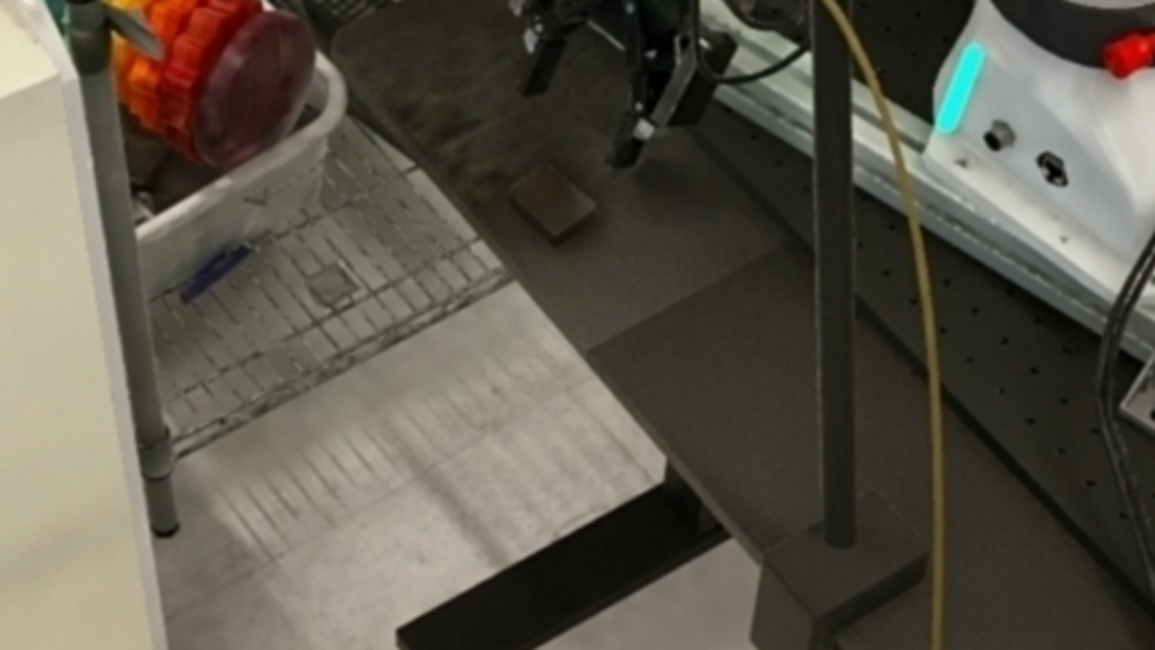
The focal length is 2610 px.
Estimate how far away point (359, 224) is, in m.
2.579
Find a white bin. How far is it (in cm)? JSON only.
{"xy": [193, 218], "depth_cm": 227.6}
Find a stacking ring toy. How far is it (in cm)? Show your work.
Location: (270, 79)
Opposite edges: (217, 167), (293, 15)
Span in the image = √((293 − 217)² + (167 − 15)²) = 170 px
Real span ≈ 14.6 cm
Distance = focal length × real span ÷ span in the image = 2610 × 14.6 ÷ 170 = 224.2 cm
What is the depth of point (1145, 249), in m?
1.436
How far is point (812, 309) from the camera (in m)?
1.544
